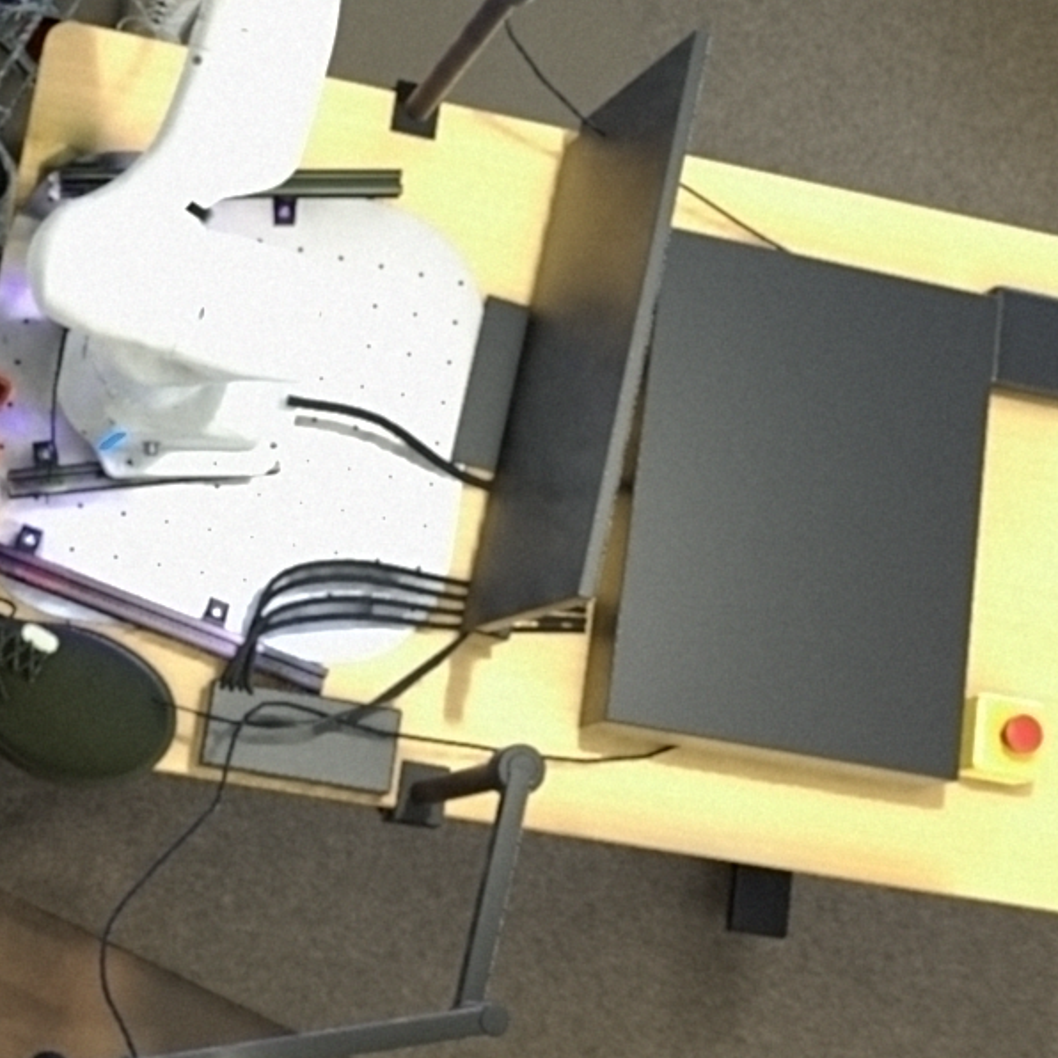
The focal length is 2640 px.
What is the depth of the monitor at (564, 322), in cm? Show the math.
Physical size ≈ 52.7 cm
Edge pixels: (498, 644), (611, 97)
Size in the image = sqrt((611 - 498)^2 + (644 - 97)^2) = 559 px
Depth = focal length * physical size / size in the image = 2640 * 52.7 / 559 = 248.9 cm
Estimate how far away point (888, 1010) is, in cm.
340.6
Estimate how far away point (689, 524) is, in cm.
249.0
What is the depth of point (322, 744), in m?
2.40
